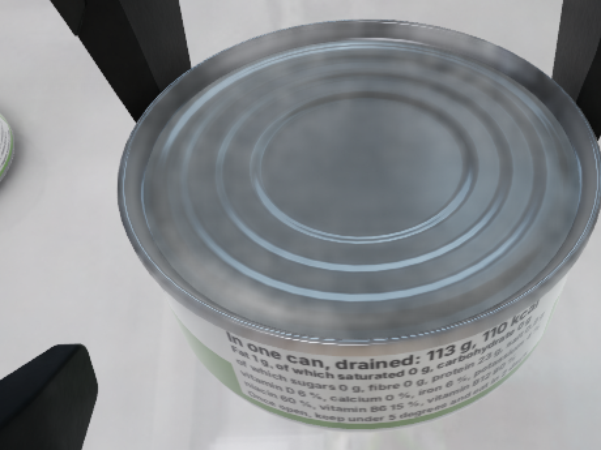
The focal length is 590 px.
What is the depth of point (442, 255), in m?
0.09
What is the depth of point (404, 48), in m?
0.13
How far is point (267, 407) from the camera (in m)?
0.10
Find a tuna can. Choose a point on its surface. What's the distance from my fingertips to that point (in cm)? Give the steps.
Where the fingertips would meet: pixel (363, 373), depth ≈ 9.5 cm
Tuna can: pixel (314, 178), depth ≈ 10.8 cm
Ahead = object depth - fingertip depth = 10.8 - 9.5 = 1.3 cm
Right of the fingertips ≈ -1.0 cm
Down from the fingertips ≈ -3.2 cm
Total distance = √(ahead² + right² + down²) = √(1.3² + (-1.0)² + (-3.2)²) = 3.6 cm
